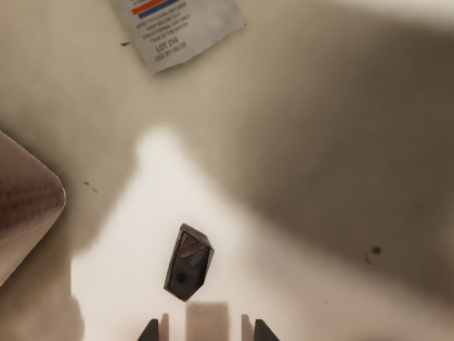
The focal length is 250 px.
Looking through the wrist camera, the vertical separation between the gripper's forward line and pixel x=332, y=121 is 8.9 cm up.
Looking through the wrist camera, the vertical separation between the gripper's forward line and pixel x=29, y=331 is 4.9 cm down.
Measured from the fingertips, the small black block near x=185, y=283 is 3.2 cm away.
